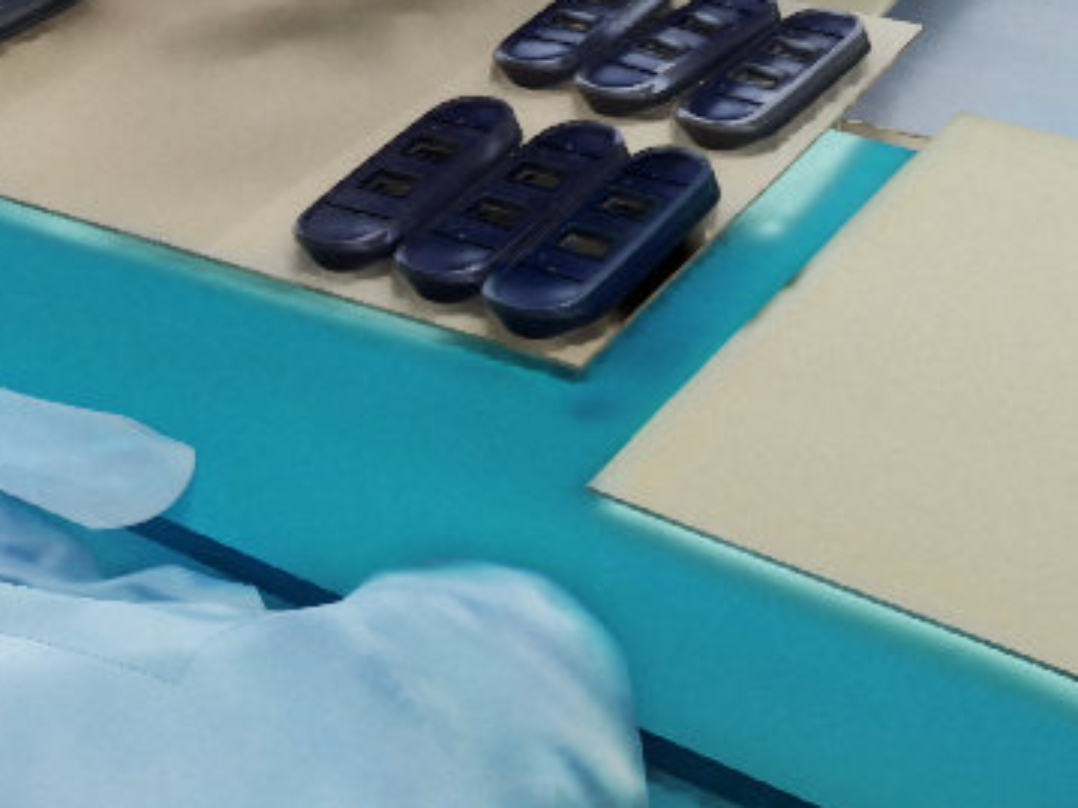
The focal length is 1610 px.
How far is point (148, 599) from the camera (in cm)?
55.8
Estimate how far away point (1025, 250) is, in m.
0.735
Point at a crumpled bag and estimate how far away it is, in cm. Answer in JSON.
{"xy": [481, 665], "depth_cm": 50.7}
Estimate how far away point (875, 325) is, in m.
0.688
